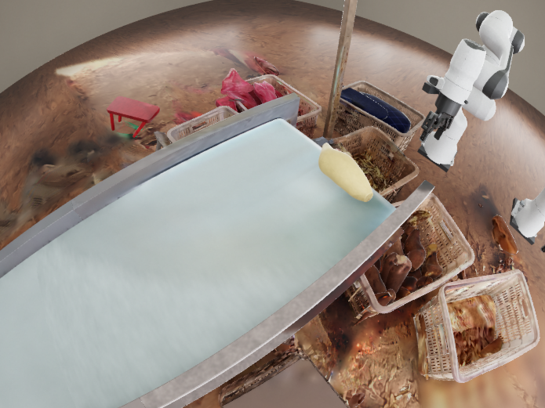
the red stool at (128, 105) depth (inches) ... 57
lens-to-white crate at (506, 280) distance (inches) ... 32
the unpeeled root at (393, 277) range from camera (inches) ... 35
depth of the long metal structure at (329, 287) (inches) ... 18
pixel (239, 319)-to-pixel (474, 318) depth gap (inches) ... 14
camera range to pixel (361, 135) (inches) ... 49
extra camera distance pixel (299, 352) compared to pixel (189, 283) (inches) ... 13
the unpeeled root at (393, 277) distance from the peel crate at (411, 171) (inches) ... 21
